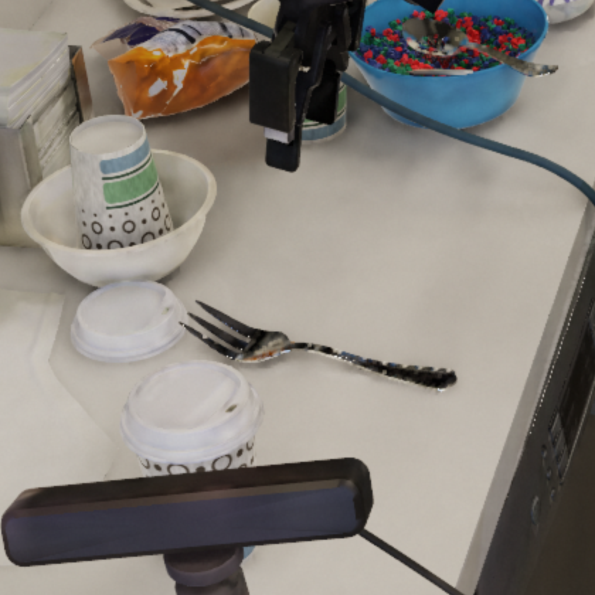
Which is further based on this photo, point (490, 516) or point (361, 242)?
point (361, 242)

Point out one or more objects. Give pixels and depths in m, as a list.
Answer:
- orange snack bag [193, 72]: 1.924 m
- power cable [452, 132]: 1.760 m
- white sheet [23, 425]: 1.595 m

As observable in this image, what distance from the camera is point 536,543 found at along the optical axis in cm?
160.8

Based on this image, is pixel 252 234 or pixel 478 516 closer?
pixel 478 516

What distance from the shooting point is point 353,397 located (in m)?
1.583

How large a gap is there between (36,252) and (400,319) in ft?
1.061

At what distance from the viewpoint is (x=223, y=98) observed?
1970mm

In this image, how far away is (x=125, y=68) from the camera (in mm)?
1916

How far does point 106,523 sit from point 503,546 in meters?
0.561

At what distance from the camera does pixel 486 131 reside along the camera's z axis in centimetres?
187.3

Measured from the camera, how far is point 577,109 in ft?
6.187

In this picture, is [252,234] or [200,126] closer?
[252,234]

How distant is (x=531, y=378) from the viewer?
1597 millimetres

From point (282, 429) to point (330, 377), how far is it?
0.221 ft

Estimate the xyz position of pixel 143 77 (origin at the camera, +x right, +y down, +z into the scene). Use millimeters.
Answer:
(-134, -191, 1909)

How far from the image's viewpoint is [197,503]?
1018 mm

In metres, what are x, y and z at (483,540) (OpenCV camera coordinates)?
(0.125, 0.163, 1.480)

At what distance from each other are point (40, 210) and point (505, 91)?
16.04 inches
